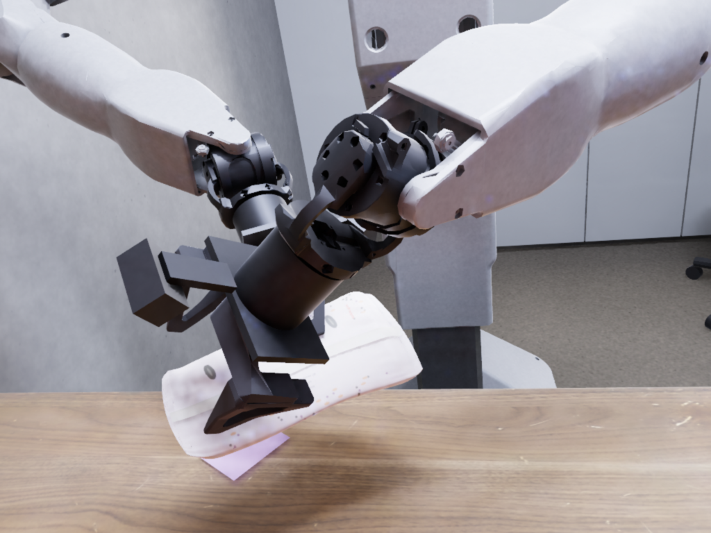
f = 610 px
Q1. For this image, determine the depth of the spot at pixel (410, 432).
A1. That's 62.9 cm.

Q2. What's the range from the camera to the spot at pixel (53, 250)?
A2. Close to 131.2 cm.

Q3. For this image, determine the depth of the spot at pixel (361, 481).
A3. It's about 57.9 cm away.

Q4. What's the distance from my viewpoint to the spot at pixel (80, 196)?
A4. The camera is 141.0 cm from the spot at pixel (80, 196).

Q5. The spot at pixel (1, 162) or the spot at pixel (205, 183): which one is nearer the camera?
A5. The spot at pixel (205, 183) is in front.

